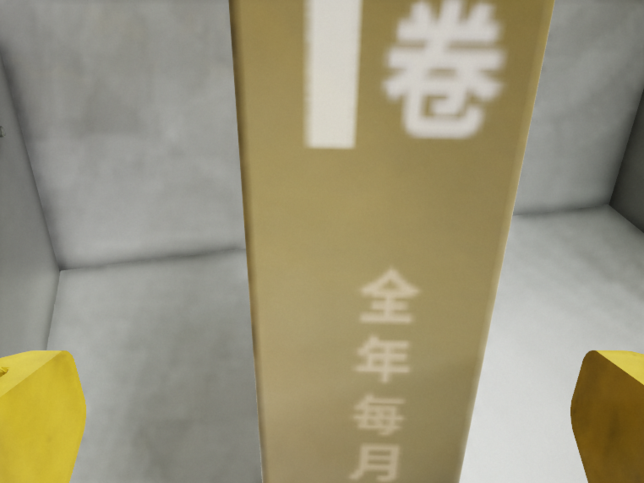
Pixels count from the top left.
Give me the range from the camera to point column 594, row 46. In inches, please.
about 15 in
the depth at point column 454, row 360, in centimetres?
about 10 cm
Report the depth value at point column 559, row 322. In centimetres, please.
about 34 cm
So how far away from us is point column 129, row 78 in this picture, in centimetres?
about 32 cm
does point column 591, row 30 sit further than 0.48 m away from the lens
no
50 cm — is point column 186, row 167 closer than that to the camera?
yes
